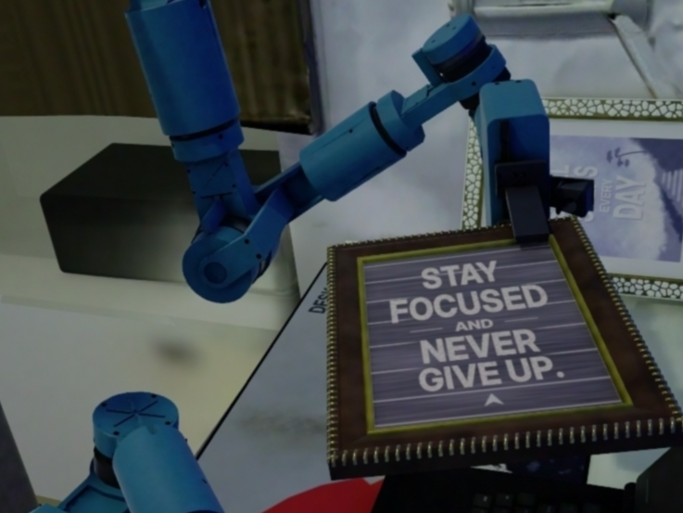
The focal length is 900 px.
closer one (the point at (56, 189), the point at (212, 224)) ... the point at (212, 224)
closer one (the point at (131, 211), the point at (304, 310)) ... the point at (304, 310)
the point at (470, 42) depth from viewpoint ... 86.6 centimetres
